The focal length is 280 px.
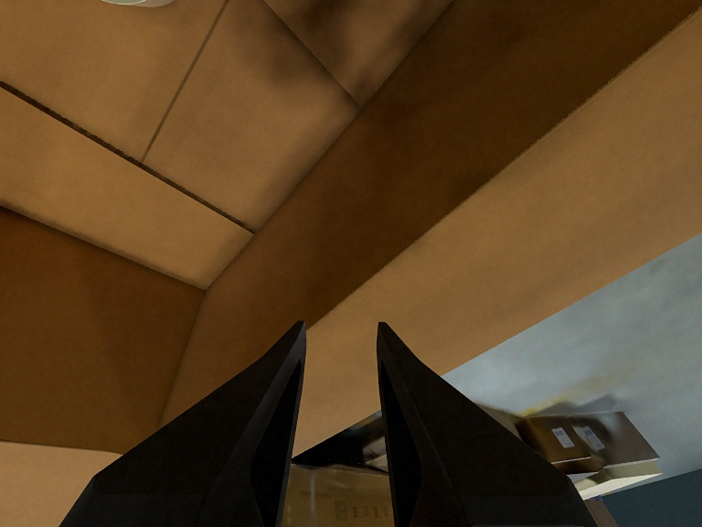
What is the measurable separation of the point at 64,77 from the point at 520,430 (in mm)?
1612

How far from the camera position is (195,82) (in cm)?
29.6

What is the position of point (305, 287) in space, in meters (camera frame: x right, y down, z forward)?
(-0.035, 0.019, 0.219)

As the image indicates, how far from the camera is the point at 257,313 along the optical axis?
26.7cm

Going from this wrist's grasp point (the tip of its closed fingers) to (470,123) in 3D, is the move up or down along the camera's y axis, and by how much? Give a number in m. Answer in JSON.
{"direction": "up", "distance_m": 0.111}

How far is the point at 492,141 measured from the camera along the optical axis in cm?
14.5

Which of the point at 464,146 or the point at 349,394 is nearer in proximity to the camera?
the point at 464,146

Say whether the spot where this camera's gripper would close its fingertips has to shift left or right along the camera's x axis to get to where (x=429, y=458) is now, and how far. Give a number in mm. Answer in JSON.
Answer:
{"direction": "right", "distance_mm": 18}

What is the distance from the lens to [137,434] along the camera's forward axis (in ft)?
0.990

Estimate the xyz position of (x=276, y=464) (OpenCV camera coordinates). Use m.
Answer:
(-0.023, 0.061, 0.086)

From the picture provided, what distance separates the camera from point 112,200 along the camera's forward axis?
1.165ft

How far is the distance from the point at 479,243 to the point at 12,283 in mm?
467

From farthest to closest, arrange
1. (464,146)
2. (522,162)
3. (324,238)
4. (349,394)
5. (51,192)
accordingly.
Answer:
(51,192) → (349,394) → (324,238) → (464,146) → (522,162)

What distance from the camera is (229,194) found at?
0.379 metres

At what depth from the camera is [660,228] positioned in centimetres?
18.0

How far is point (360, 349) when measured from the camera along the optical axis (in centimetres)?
21.6

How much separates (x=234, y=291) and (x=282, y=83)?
0.248 m

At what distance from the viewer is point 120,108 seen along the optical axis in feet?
0.987

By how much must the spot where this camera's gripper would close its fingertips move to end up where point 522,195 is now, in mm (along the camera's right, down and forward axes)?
(90, -63, 24)

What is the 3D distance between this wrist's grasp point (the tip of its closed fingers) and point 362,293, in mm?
56

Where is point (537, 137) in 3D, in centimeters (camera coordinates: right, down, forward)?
(8.3, -5.6, 12.5)

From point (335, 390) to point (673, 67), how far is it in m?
0.279

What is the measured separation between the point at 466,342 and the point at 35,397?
0.403m

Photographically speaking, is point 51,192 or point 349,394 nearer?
point 349,394

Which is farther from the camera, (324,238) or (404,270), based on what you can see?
(324,238)

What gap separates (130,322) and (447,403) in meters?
0.434

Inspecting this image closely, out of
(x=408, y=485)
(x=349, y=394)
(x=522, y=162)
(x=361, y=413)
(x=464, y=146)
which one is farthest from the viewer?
(x=361, y=413)
